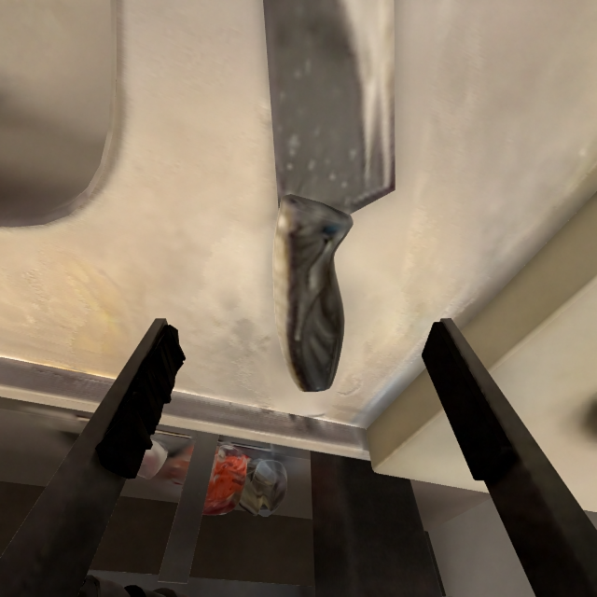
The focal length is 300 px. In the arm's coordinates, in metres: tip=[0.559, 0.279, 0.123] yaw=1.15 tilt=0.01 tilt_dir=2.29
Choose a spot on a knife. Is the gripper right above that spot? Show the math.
Knife: at (348, 74)
Spot straight below the gripper: (301, 280)
Error right in the image ≈ 0.017 m
Error up in the image ≈ 0.082 m
Image right, in the arm's axes = (cos(yaw), sin(yaw)) = (cos(1.15), sin(1.15)) = (0.408, 0.913)
Image up, in the arm's axes = (-sin(yaw), cos(yaw)) = (-0.913, 0.408)
Move = error right · image right + error up · image up = 0.017 · (0.408, 0.913) + 0.082 · (-0.913, 0.408) = (-0.068, 0.049) m
New position = tip + move = (0.559, 0.279) + (-0.068, 0.049) = (0.491, 0.328) m
Distance to move = √((-0.068)² + 0.049²) = 0.084 m
Lined up (within 0.02 m)? 0.084 ≥ 0.02, so no
